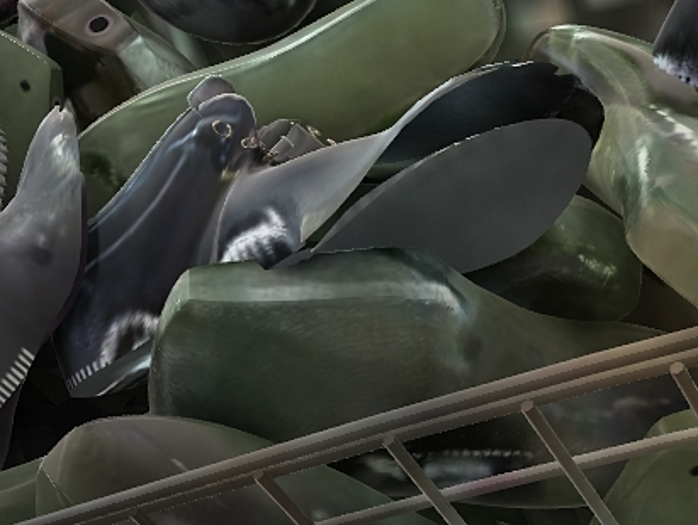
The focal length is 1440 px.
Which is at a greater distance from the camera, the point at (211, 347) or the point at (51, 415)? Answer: The point at (51, 415)
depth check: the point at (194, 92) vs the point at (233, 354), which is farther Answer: The point at (194, 92)
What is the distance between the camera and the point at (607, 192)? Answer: 686 millimeters
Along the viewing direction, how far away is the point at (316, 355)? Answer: 612 millimeters
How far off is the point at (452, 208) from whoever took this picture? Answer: 640 millimeters
